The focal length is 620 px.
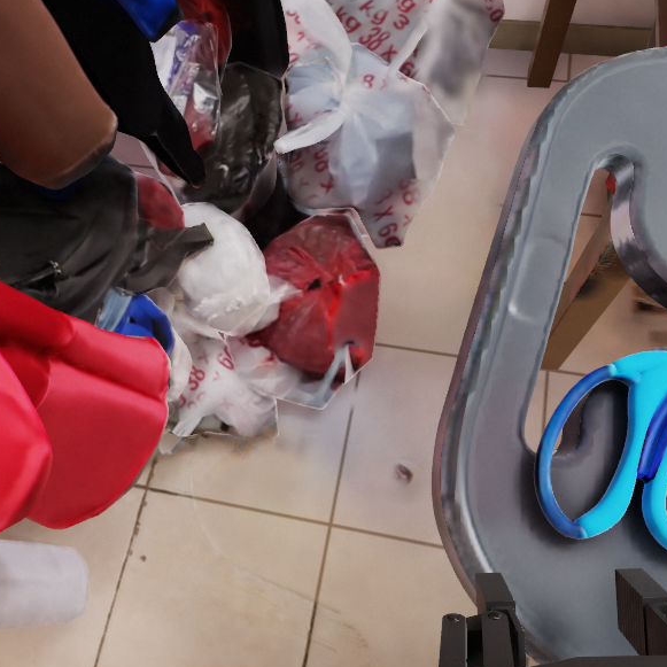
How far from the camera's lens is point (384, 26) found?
3.475 feet

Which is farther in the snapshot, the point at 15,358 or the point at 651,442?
the point at 15,358

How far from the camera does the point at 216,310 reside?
96.5 cm

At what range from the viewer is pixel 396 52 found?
1.05m

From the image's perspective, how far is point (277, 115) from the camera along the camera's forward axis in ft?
3.55

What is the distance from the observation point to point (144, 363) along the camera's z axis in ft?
1.75

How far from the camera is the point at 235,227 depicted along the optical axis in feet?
3.33

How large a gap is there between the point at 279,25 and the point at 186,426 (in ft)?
2.32

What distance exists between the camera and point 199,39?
3.169 ft

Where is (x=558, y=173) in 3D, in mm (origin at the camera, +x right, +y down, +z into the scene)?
(102, -72, 278)

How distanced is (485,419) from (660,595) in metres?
0.09

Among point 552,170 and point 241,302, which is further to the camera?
point 241,302

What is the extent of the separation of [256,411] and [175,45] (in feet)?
2.02

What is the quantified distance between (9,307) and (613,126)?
32.1cm

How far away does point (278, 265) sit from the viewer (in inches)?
43.77

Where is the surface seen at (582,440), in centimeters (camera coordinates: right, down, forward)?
(9.5, 4.1, 23.6)

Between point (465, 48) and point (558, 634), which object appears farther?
point (465, 48)
